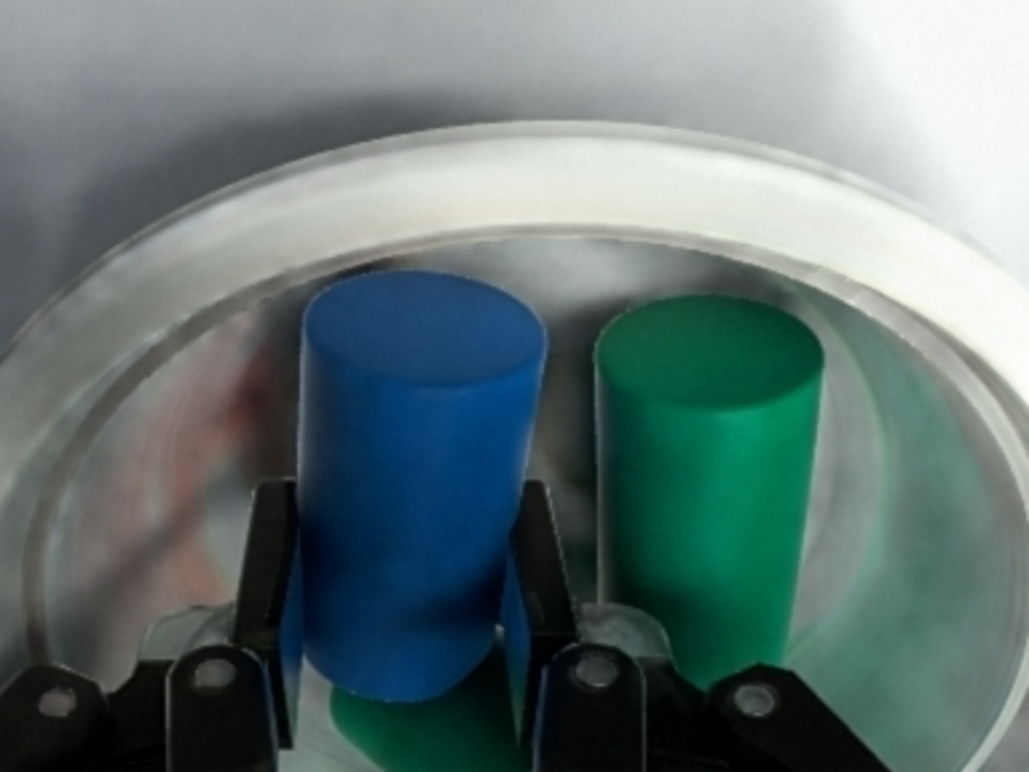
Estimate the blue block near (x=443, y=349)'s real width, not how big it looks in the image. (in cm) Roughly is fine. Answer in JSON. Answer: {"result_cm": 3}
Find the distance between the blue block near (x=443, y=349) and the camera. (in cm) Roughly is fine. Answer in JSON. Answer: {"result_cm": 13}
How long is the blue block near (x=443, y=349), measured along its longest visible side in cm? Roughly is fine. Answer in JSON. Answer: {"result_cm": 6}
